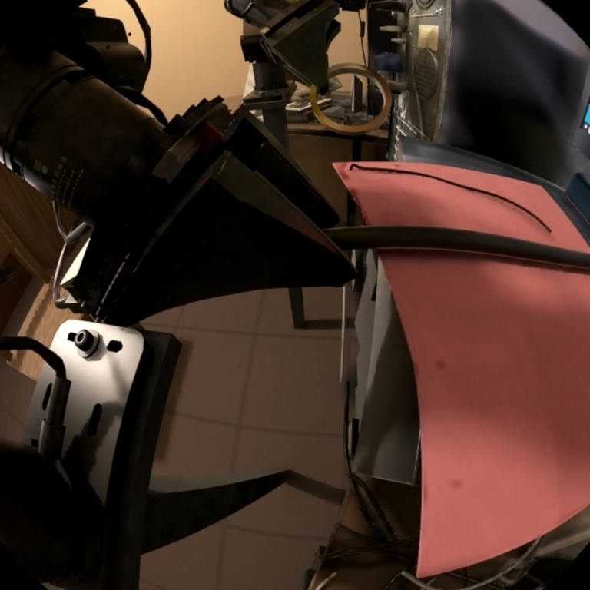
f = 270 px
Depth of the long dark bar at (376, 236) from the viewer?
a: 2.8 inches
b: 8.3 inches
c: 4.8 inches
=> c
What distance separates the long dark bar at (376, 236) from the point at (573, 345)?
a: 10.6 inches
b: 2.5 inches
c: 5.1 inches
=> c
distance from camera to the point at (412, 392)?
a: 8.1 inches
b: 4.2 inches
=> b
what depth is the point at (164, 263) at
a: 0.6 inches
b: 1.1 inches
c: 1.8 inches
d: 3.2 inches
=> d
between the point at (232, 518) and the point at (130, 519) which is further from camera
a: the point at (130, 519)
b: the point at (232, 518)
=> b
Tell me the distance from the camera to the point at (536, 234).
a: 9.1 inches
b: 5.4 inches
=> b
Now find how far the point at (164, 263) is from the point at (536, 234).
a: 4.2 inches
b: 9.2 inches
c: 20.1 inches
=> b
